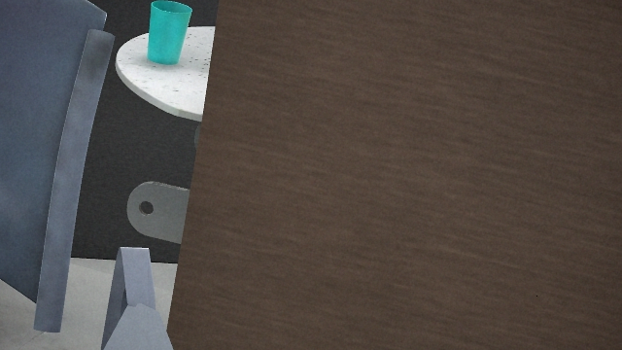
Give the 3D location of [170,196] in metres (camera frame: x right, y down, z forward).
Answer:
(-0.162, 0.025, 2.917)

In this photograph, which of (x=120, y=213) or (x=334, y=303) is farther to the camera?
(x=120, y=213)

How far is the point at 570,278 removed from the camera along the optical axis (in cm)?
277.1

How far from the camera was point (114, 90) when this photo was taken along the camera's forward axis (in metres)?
4.697

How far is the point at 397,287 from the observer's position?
281.9cm

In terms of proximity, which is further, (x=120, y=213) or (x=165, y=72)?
(x=120, y=213)

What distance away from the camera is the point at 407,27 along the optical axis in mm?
2731

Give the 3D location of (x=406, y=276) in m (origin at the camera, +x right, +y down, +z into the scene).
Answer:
(0.107, 0.113, 2.813)

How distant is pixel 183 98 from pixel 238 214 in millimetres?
147

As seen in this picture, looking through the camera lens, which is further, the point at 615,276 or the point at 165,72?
the point at 165,72

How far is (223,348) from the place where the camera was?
9.471 ft

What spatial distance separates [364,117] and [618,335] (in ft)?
1.209

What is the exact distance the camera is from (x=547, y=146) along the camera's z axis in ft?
8.971

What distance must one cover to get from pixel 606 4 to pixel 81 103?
739 mm

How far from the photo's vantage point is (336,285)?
2.834m

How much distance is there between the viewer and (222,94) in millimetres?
2800

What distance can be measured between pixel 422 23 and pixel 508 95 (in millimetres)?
122

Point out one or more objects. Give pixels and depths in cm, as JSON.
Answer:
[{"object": "teal cup", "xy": [161, 47], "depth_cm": 296.0}]
